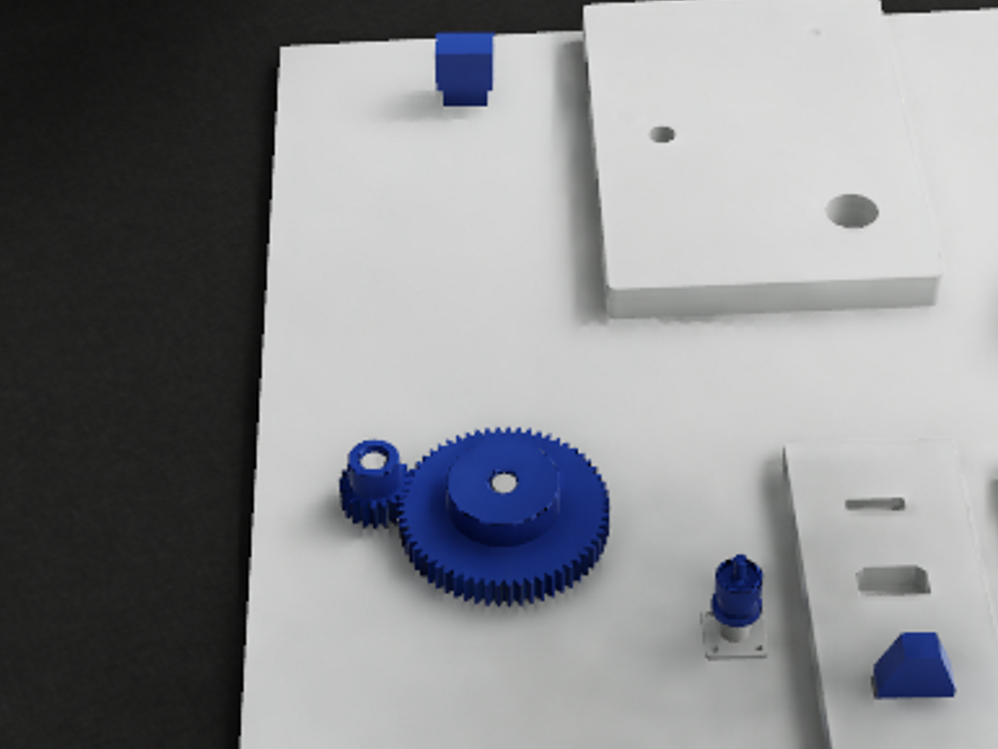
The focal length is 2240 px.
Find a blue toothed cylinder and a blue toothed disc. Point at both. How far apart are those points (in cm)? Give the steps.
Blue toothed cylinder: pixel (361, 498), depth ≈ 67.2 cm
Blue toothed disc: pixel (439, 514), depth ≈ 66.6 cm
Gap in the image plane ≈ 2.3 cm
Depth gap = 67.2 − 66.6 = 0.6 cm
Distance = √(gap in the image plane² + depth gap²) = √(2.3² + 0.6²) = 2.4 cm
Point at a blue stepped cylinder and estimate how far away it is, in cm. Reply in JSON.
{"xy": [734, 584], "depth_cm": 62.0}
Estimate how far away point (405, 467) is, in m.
0.680
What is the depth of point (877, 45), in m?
0.789
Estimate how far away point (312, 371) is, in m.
0.727
